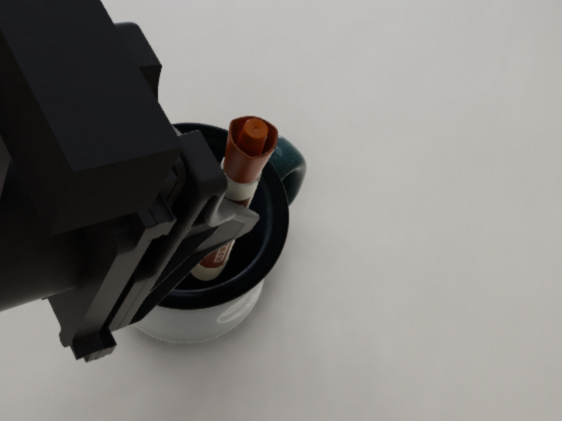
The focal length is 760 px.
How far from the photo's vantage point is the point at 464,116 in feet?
1.82

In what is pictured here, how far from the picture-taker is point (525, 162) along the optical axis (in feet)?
1.79

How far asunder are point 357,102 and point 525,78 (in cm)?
13.5

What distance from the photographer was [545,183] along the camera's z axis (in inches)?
21.26

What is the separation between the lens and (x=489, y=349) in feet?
1.60

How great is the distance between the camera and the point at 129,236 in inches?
8.61

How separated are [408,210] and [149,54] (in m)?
0.31

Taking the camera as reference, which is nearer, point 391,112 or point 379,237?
point 379,237

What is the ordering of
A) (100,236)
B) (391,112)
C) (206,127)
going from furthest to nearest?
(391,112), (206,127), (100,236)

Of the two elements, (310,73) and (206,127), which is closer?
(206,127)

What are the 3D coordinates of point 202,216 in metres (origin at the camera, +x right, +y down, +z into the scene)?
(-0.027, 0.002, 0.259)

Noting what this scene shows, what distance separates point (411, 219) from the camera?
0.52m

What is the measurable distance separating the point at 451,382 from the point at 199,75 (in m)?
0.27

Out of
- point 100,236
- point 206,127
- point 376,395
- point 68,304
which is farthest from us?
point 376,395

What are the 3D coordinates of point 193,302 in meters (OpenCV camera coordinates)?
(-0.043, 0.045, 0.376)

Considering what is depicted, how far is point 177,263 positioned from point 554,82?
0.40 metres

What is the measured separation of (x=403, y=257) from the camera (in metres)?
0.50

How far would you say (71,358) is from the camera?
453 millimetres

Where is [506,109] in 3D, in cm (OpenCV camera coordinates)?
(16.7, -7.5, 56.1)

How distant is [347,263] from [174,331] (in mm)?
126

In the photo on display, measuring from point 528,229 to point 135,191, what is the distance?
1.343ft

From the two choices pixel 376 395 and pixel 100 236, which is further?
pixel 376 395

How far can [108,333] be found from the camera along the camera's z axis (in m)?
0.28
